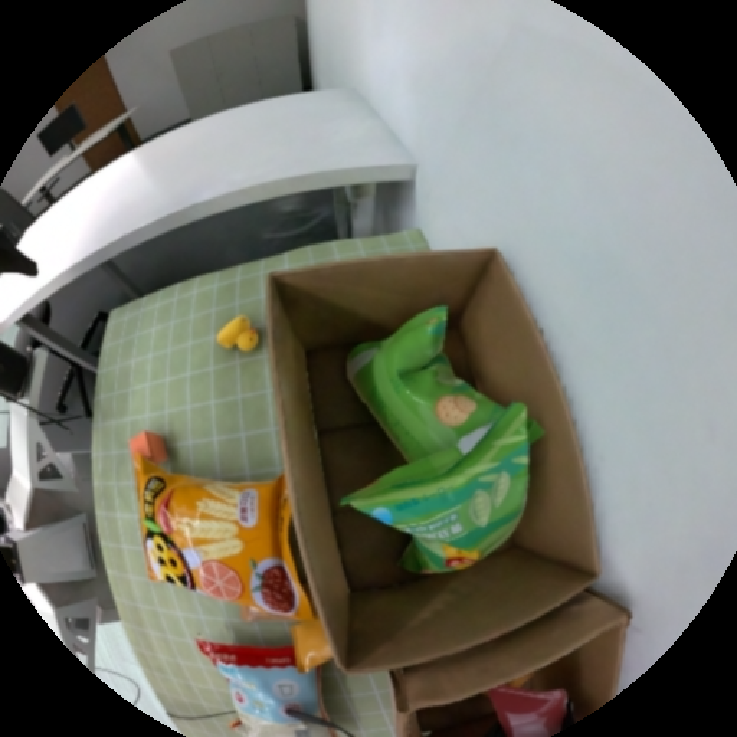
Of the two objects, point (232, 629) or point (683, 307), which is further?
point (232, 629)

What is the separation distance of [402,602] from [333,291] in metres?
0.30

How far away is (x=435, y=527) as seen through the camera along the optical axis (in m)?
0.16

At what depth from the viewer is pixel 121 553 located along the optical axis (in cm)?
23.4

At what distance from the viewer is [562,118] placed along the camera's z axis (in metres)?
0.10

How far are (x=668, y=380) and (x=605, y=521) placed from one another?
0.12 meters

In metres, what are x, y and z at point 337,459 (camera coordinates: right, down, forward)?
(-0.034, 0.101, 0.300)

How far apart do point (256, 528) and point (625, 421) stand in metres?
0.29

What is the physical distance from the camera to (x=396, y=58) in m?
0.27

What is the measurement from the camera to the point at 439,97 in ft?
0.75

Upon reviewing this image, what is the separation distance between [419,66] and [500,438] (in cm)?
47.4

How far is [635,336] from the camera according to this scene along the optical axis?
115 mm

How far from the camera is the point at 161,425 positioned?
30.8 centimetres

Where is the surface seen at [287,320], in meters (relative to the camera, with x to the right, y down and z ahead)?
(-0.079, -0.047, 0.266)

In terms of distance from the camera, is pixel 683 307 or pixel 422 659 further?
pixel 422 659

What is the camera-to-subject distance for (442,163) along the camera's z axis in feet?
0.96

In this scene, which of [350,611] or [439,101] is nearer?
[350,611]
